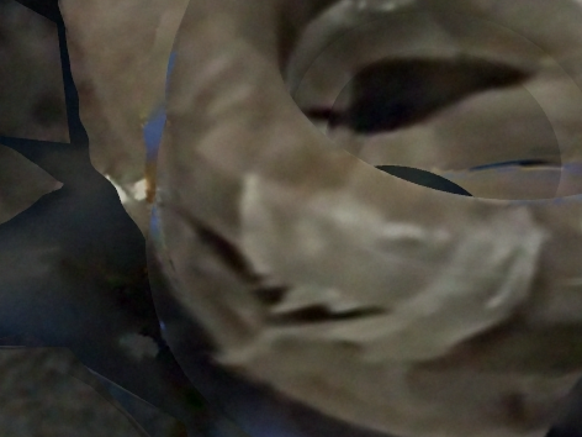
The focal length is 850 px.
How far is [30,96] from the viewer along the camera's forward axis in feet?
0.815

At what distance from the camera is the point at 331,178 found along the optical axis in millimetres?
151

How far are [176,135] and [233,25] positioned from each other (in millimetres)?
26

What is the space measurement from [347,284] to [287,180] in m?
0.021

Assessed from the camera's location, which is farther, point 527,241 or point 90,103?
point 90,103

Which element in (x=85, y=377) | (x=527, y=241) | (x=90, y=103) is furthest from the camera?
(x=90, y=103)

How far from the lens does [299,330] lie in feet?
0.546

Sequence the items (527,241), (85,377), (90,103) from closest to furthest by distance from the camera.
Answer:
(527,241)
(85,377)
(90,103)

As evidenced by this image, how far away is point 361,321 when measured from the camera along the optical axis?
15.2cm

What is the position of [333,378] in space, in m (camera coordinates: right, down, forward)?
(0.008, 0.031, 0.172)

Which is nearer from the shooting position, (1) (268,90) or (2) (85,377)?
(1) (268,90)

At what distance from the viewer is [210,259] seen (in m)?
0.175

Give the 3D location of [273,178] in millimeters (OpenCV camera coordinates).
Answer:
(-3, -7, 152)

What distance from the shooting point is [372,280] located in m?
0.146

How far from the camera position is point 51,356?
0.193 metres

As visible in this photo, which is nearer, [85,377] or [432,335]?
[432,335]

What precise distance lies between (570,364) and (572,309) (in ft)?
0.051

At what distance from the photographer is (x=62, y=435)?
0.598 feet

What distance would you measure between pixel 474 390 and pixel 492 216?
3.5cm

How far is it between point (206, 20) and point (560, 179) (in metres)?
0.088

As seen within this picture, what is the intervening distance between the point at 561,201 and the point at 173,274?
8.4cm

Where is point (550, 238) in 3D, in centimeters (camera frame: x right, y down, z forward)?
(4.2, 0.3, 14.6)

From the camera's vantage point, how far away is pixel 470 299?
0.469 ft
